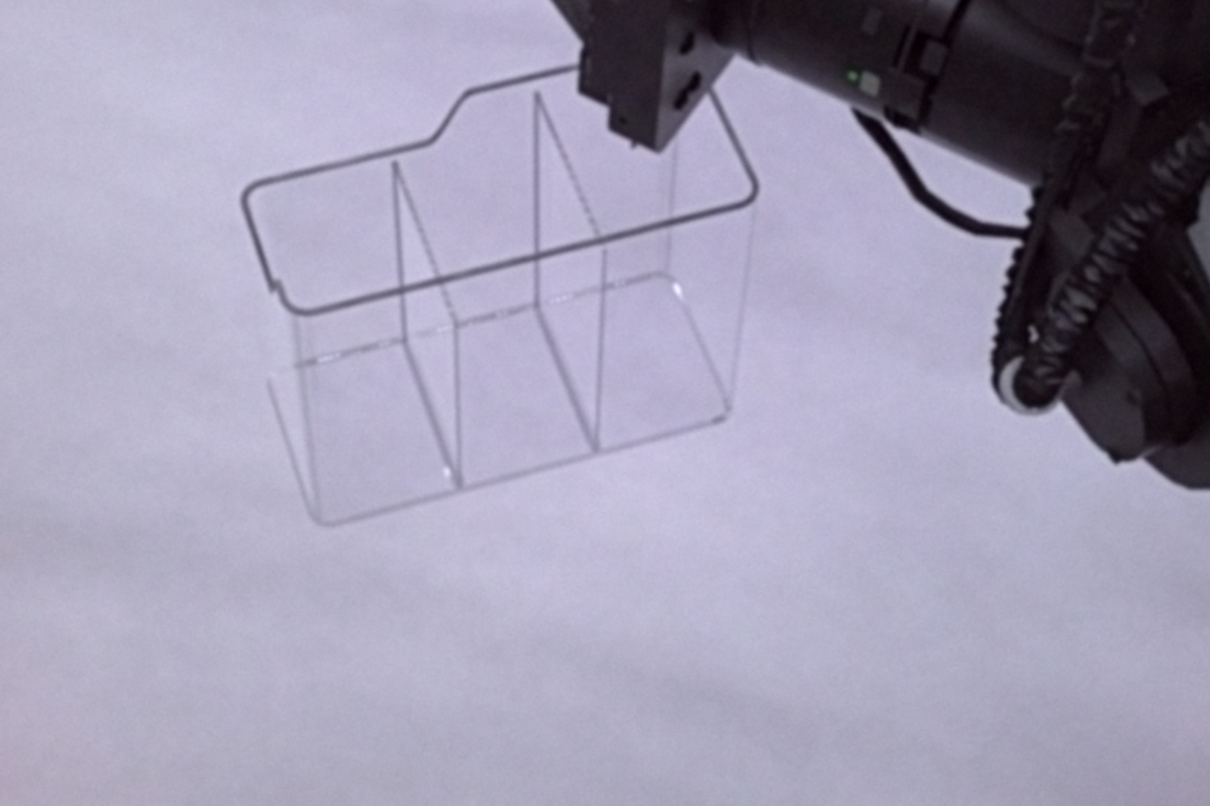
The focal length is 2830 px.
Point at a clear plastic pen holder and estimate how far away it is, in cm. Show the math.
Pixel: (463, 275)
Opposite edges: (264, 344), (756, 212)
Size in the image = √((756 - 264)² + (344 - 212)²) = 509 px
True size ≈ 13.7 cm
Depth = focal length × true size / size in the image = 2830 × 13.7 / 509 = 76.2 cm
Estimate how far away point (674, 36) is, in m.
0.63
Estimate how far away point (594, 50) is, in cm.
64.3
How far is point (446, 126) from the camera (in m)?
0.77
